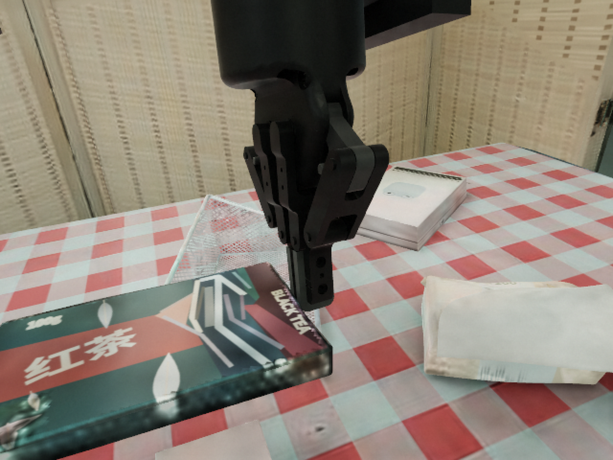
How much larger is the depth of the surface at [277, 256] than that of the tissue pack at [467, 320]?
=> My estimate is 7.6 inches.
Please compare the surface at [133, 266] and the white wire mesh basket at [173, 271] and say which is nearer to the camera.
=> The white wire mesh basket at [173, 271], by the look of it.
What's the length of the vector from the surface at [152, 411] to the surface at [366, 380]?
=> About 8.2 inches.
